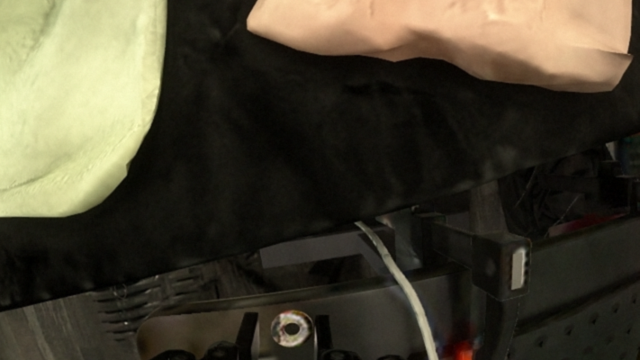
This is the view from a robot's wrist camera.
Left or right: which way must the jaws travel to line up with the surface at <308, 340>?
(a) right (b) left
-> a
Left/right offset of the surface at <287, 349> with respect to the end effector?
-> right: 0.001 m
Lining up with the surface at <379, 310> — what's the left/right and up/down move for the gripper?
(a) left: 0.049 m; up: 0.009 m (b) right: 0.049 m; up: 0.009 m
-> b
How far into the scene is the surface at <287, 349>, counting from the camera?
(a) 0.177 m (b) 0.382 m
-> a
